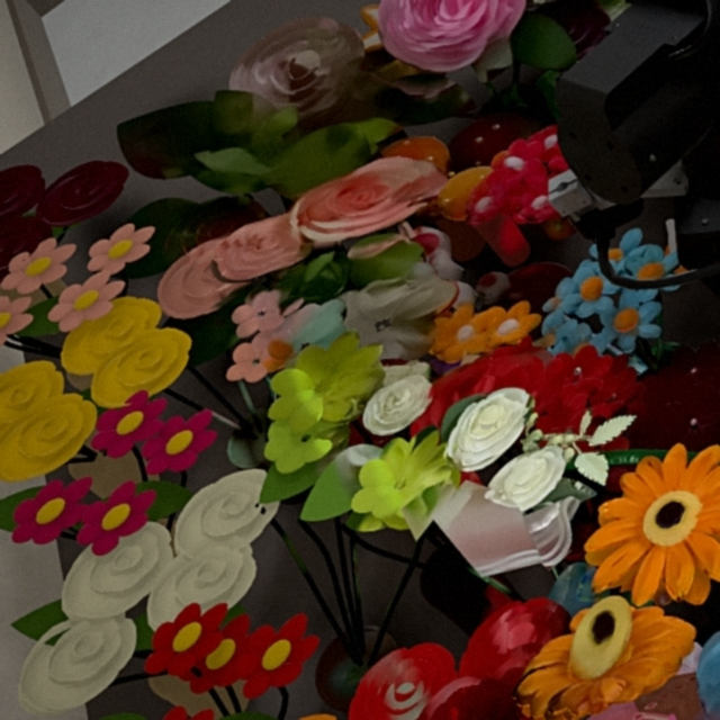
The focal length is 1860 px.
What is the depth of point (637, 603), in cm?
93.6
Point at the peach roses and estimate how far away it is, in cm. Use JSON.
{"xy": [334, 201], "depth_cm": 121.4}
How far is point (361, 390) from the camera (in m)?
1.069
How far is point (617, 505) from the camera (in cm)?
97.7
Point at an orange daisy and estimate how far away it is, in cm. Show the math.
Location: (569, 684)
Edge pixels: (519, 705), (677, 617)
Apparent size = sqrt((677 - 519)^2 + (705 - 617)^2) = 181 px
True size ≈ 8.5 cm
Depth = focal length * true size / apparent size = 1860 * 8.5 / 181 = 87.3 cm
